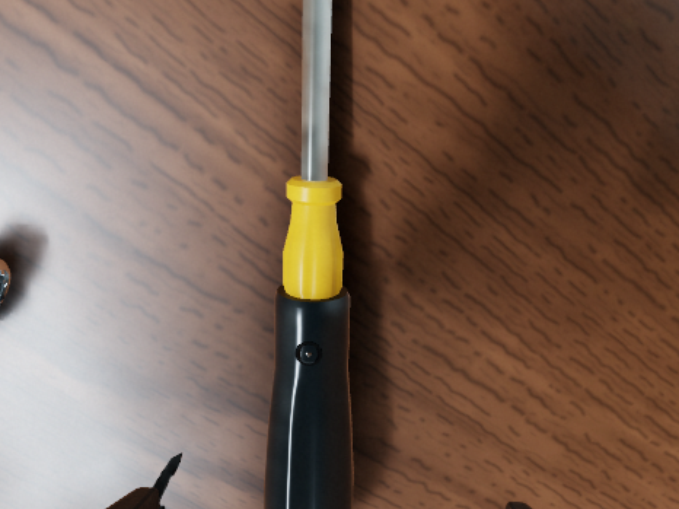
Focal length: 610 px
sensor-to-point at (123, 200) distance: 14.2cm
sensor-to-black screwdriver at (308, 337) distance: 13.2cm
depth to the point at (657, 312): 14.5cm
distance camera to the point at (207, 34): 13.0cm
